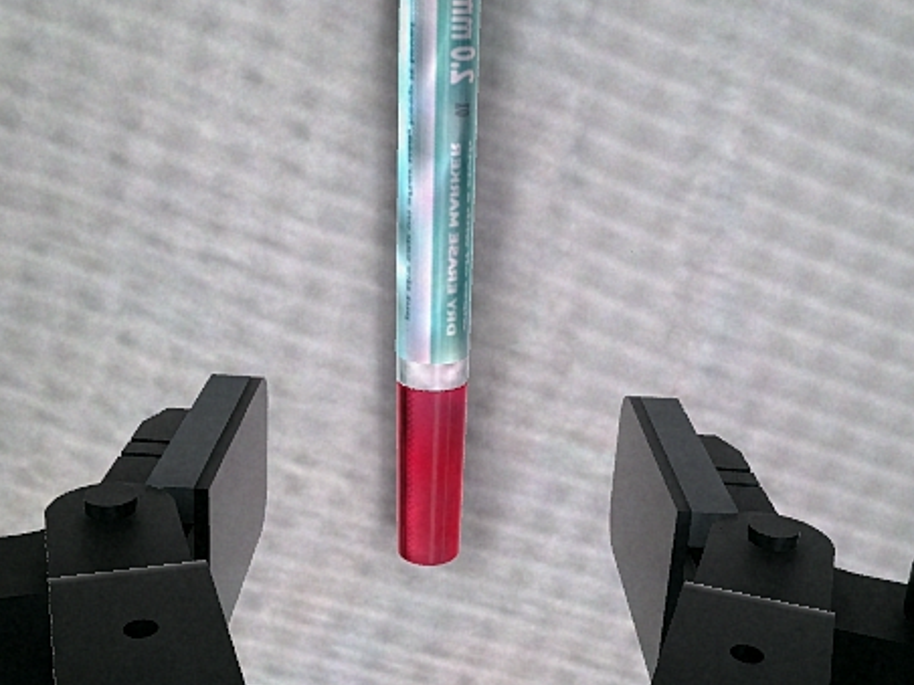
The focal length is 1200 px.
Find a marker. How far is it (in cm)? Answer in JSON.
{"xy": [425, 310], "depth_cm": 25.0}
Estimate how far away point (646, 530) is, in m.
0.140
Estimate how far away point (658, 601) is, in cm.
13.1
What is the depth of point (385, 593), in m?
0.290
